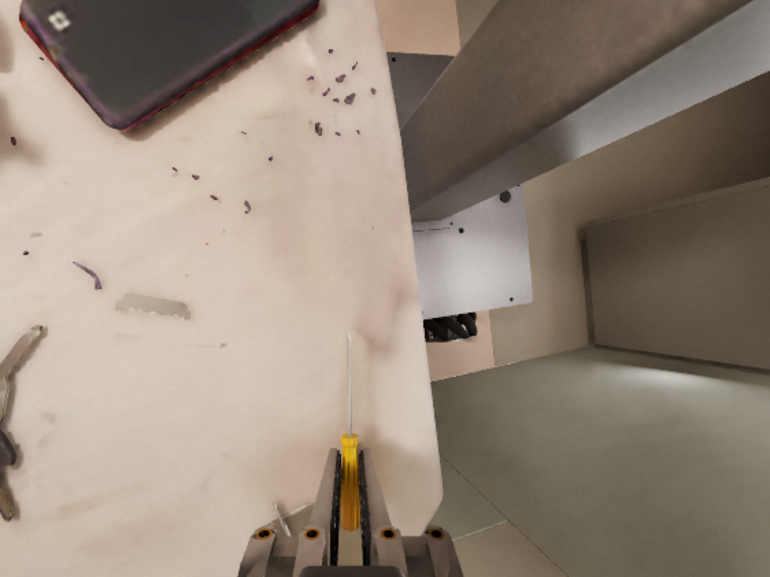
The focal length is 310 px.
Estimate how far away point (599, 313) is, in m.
1.129
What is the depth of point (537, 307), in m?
1.145
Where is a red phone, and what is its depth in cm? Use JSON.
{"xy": [210, 77], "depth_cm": 20.4}
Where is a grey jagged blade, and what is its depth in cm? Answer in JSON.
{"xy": [143, 300], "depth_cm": 20.3}
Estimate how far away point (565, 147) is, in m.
0.329
